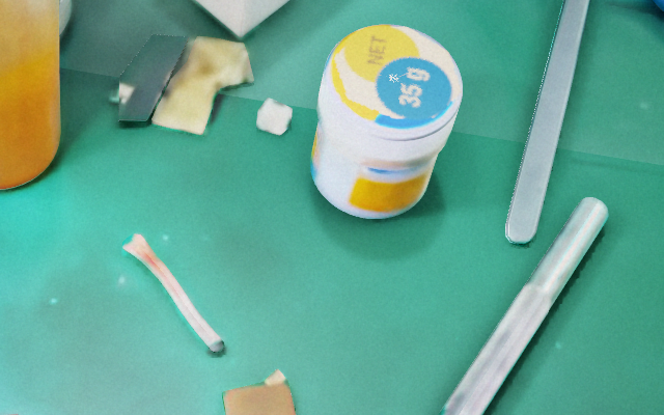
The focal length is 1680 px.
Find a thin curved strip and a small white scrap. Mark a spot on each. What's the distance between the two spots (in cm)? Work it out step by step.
Thin curved strip: at (194, 320), depth ≈ 36.9 cm
Small white scrap: at (281, 116), depth ≈ 40.0 cm
Offset in the image plane ≈ 5.0 cm
Depth offset = 40.0 - 36.9 = 3.1 cm
Distance = √(offset in the image plane² + depth offset²) = √(5.0² + 3.1²) = 5.9 cm
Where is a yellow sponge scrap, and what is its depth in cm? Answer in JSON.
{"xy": [185, 98], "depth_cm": 39.9}
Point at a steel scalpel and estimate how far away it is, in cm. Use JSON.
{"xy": [476, 395], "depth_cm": 36.1}
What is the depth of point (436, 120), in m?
0.364
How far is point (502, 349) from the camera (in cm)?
36.8
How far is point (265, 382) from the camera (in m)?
0.363
